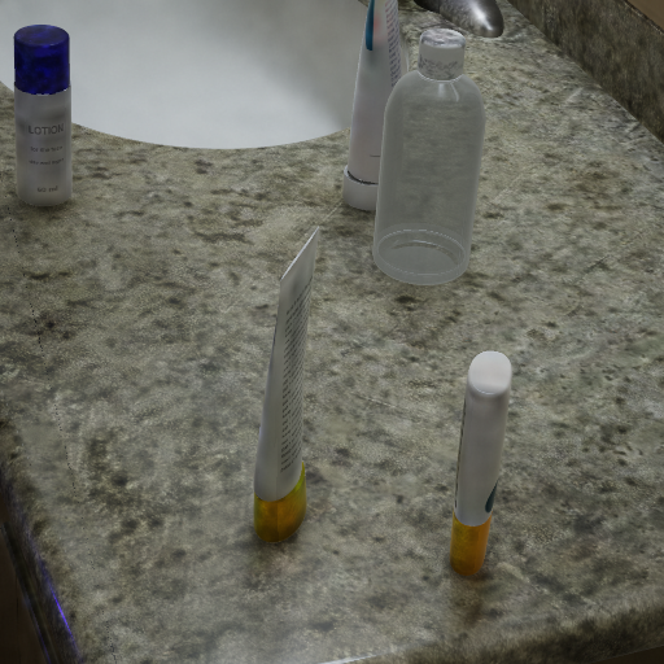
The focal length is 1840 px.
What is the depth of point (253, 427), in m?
1.051
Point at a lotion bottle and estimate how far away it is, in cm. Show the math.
Position in the image: (33, 144)
Opposite edges: (15, 143), (71, 143)
Apparent span = 71 - 15 = 56 px
True span ≈ 3.7 cm
Distance = focal length * true span / apparent span = 1840 * 3.7 / 56 = 121.6 cm
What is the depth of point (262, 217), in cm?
125.1
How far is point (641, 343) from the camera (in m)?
1.148
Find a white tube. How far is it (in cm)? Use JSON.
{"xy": [283, 457], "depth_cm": 94.5}
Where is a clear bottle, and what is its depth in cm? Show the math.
Position in the image: (442, 154)
Opposite edges: (420, 284), (438, 79)
Apparent span = sqrt((438 - 420)^2 + (284 - 79)^2) = 206 px
True span ≈ 13.6 cm
Distance = focal length * true span / apparent span = 1840 * 13.6 / 206 = 121.5 cm
